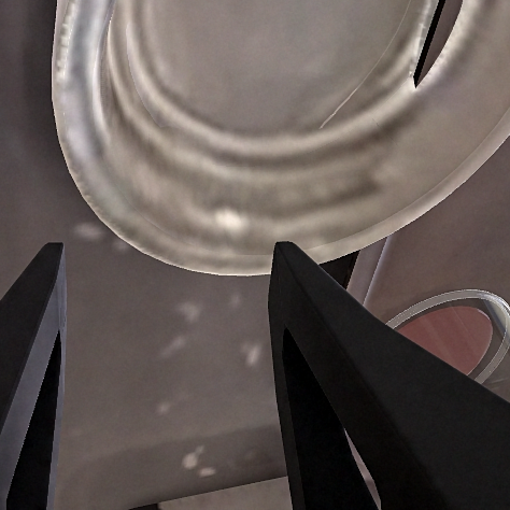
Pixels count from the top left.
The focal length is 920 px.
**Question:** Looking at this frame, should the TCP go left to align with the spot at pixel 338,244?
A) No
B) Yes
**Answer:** A

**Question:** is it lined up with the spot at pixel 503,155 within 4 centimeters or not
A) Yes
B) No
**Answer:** B

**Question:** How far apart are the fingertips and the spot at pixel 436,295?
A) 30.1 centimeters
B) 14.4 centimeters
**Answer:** B

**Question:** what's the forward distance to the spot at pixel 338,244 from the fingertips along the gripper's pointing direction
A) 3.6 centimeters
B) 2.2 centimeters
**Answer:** A

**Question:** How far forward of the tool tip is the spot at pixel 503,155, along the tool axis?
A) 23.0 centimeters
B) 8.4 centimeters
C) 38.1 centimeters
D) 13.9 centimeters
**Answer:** B

